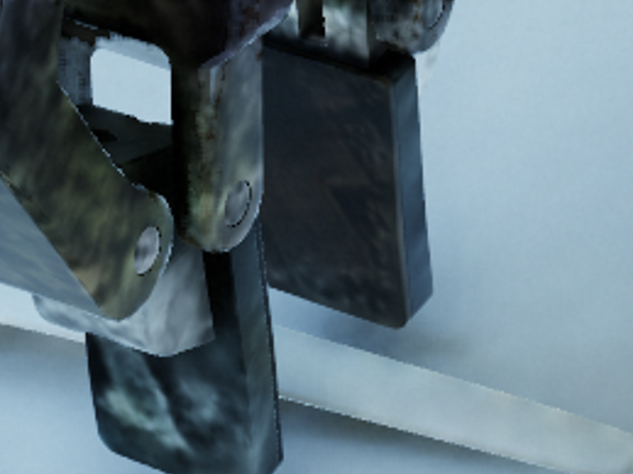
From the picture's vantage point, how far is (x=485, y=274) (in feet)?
1.767

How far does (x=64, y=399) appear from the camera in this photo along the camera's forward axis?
0.533 m

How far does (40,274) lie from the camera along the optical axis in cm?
45.3

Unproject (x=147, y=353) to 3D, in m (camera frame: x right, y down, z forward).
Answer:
(-0.019, 0.013, 0.497)

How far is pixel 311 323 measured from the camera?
53.7 cm

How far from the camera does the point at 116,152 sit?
46.6cm

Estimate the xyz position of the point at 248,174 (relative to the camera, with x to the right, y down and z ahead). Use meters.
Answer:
(-0.007, -0.007, 0.474)

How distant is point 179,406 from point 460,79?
93 millimetres

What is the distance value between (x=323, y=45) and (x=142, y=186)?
5.8 cm

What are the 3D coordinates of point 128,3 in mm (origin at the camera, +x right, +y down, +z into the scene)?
(-20, -24, 461)

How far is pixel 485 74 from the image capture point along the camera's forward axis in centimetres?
57.6

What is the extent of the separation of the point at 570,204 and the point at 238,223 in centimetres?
8.3

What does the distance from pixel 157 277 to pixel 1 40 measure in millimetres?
47

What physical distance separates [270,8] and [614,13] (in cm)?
13.1

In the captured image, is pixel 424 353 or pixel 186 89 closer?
pixel 186 89

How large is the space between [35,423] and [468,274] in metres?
0.056

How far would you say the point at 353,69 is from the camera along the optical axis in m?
0.505

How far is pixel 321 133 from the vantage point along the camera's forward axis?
1.683 feet

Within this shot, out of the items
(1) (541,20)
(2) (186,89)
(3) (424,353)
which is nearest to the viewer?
(2) (186,89)

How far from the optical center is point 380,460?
0.511 m

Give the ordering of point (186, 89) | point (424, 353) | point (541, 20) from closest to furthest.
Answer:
point (186, 89) → point (424, 353) → point (541, 20)
